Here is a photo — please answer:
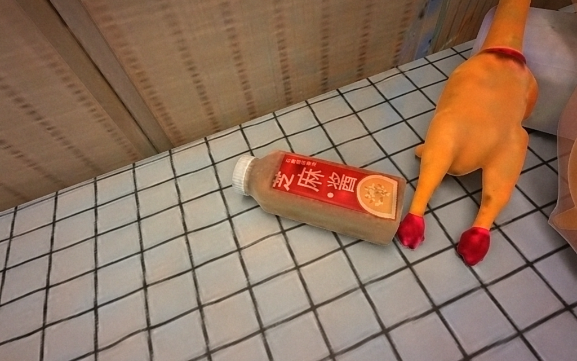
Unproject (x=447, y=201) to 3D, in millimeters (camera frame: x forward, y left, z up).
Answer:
(294, -161, -21)

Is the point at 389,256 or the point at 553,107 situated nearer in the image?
the point at 389,256

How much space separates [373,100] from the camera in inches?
15.04

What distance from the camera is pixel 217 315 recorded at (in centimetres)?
25.7

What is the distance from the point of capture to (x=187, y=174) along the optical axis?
1.137 feet

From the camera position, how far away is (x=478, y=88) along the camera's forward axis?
9.69 inches

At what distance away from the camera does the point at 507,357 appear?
0.220 m

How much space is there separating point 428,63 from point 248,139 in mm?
276

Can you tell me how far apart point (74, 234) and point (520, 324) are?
430mm

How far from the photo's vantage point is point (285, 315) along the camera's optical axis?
25.2 centimetres

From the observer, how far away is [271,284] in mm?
267

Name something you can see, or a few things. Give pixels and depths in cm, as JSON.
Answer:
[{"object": "brown bottle", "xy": [300, 184], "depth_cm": 26.0}, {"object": "orange rubber chicken", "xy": [491, 101], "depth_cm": 24.1}]

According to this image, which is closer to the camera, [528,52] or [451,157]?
[451,157]

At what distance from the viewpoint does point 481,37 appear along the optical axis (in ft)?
0.999

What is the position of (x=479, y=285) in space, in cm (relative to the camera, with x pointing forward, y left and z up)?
(24.9, -16.4, -9.0)

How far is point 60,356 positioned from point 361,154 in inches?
13.64

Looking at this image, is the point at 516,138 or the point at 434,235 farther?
the point at 434,235

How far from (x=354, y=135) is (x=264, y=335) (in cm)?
23.8
